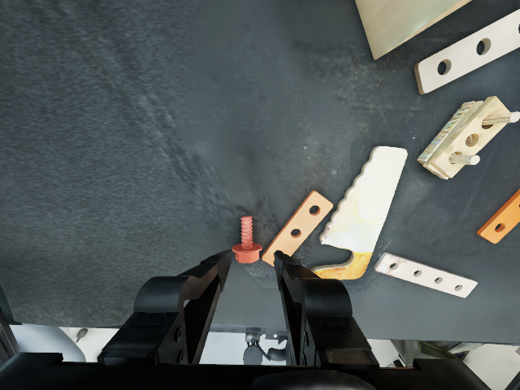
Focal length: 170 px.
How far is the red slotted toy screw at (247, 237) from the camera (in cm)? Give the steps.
True size ≈ 5.1 cm
Endpoints: (247, 216), (247, 263)
Apparent size = 263 - 216 = 47 px
Depth = focal length * true size / apparent size = 170 * 5.1 / 47 = 18.4 cm
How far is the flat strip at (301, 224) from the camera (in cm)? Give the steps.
True size ≈ 10.7 cm
Endpoints: (270, 264), (323, 197)
Apparent size = sqrt((323 - 270)^2 + (264 - 197)^2) = 85 px
Depth = focal length * true size / apparent size = 170 * 10.7 / 85 = 21.4 cm
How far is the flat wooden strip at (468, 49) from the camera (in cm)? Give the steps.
True size ≈ 3.0 cm
Endpoints: (463, 39), (478, 67)
Apparent size = sqrt((478 - 463)^2 + (67 - 39)^2) = 32 px
Depth = focal length * true size / apparent size = 170 * 3.0 / 32 = 15.9 cm
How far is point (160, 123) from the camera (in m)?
0.173
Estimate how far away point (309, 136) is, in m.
0.180
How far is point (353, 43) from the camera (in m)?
0.157
